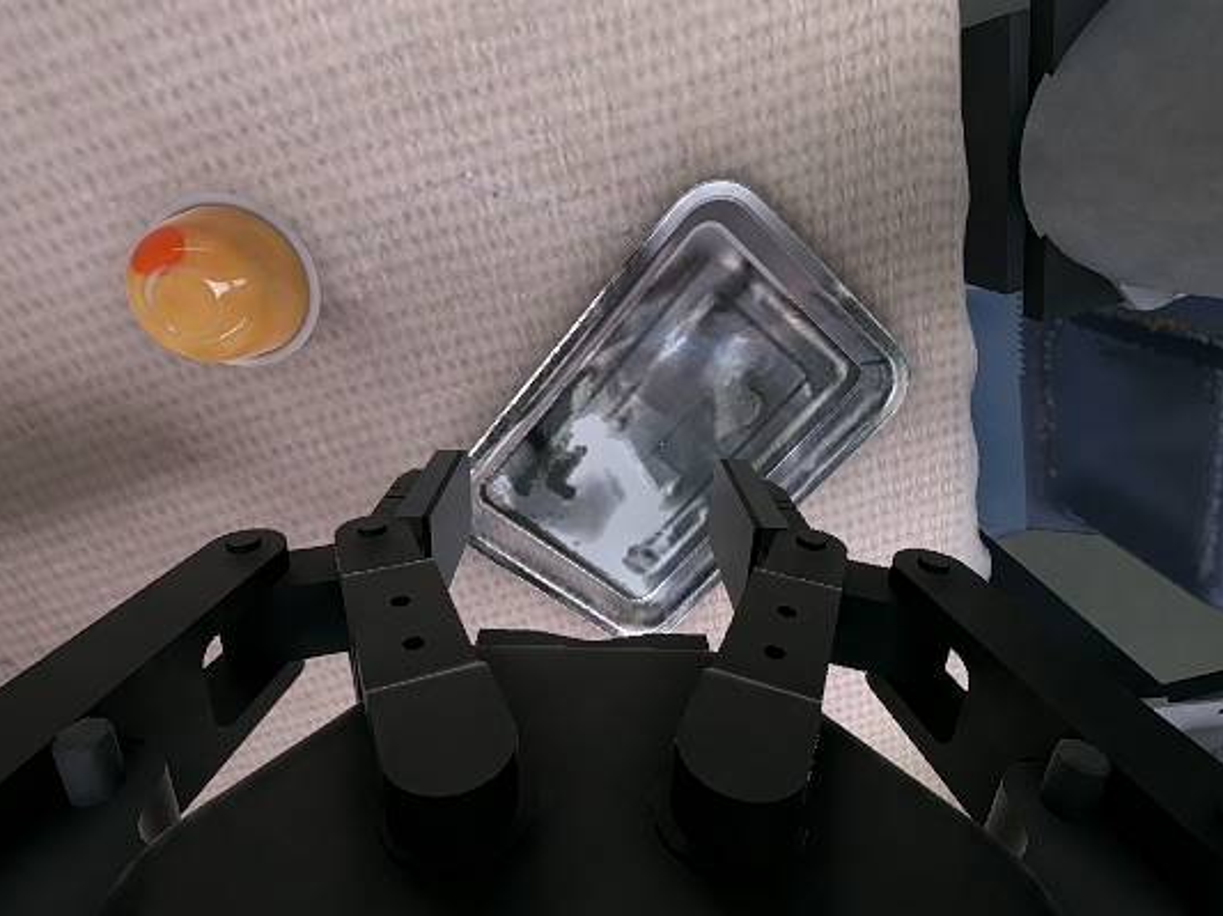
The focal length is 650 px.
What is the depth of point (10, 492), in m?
0.381
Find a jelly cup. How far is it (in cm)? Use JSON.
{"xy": [253, 297], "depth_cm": 30.6}
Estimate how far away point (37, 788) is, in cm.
6.5
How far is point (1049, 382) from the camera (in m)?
0.552
